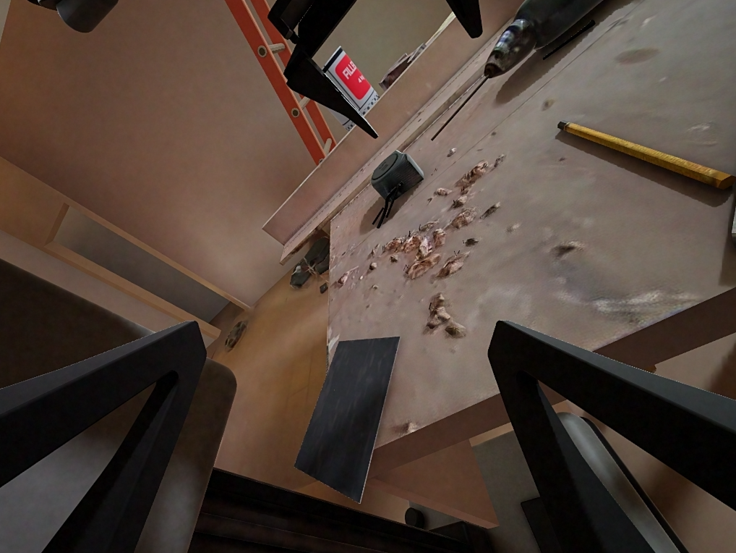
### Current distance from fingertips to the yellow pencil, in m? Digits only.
0.240

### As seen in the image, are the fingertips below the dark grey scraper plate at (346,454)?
no

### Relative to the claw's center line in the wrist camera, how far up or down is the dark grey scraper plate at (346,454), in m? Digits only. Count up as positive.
-0.178

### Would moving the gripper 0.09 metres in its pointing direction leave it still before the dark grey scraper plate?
no

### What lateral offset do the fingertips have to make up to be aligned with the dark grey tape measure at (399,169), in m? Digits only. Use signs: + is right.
0.077

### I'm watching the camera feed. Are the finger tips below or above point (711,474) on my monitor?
above

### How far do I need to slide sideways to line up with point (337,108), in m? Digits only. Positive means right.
-0.007

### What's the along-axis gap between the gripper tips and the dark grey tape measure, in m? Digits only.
0.367

